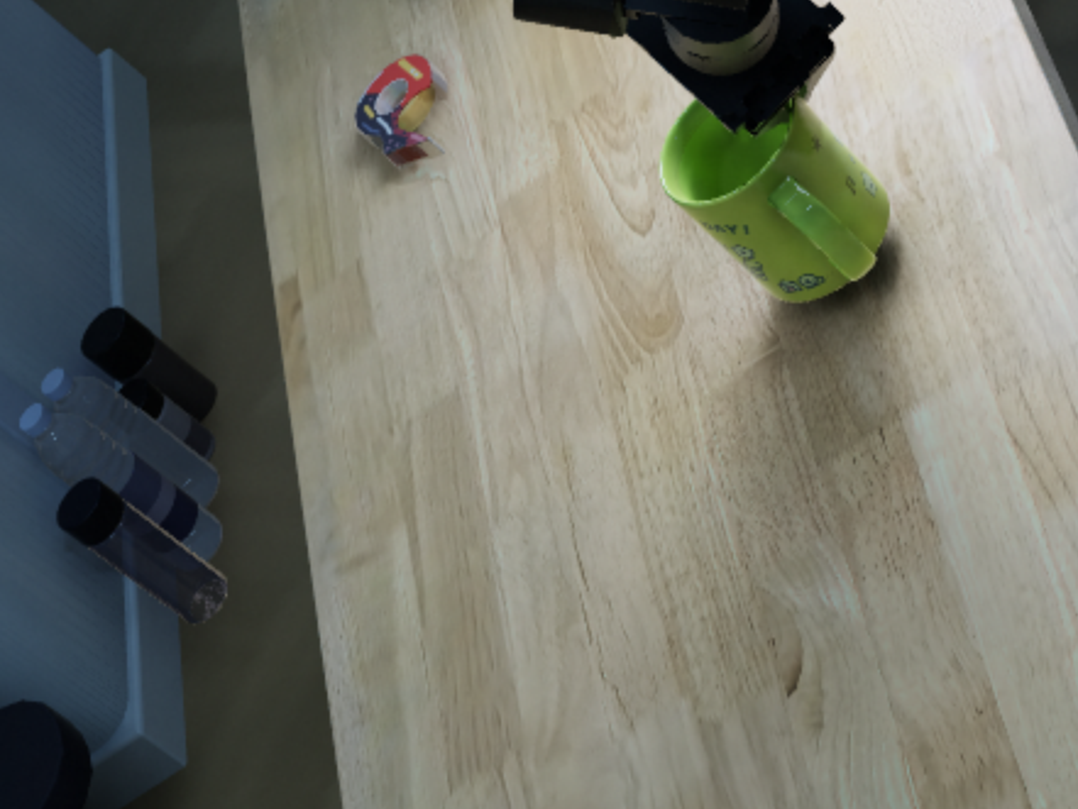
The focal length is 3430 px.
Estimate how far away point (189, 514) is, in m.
3.301
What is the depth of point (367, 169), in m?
2.195
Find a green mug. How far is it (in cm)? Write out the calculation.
Pixel: (839, 223)
Opposite edges: (721, 244), (833, 132)
Size in pixels = √((833 − 721)² + (244 − 132)²) = 158 px
Real size ≈ 8.2 cm
Distance from the camera = focal length × real size / size in pixels = 3430 × 8.2 / 158 = 178.0 cm
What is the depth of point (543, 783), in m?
1.752
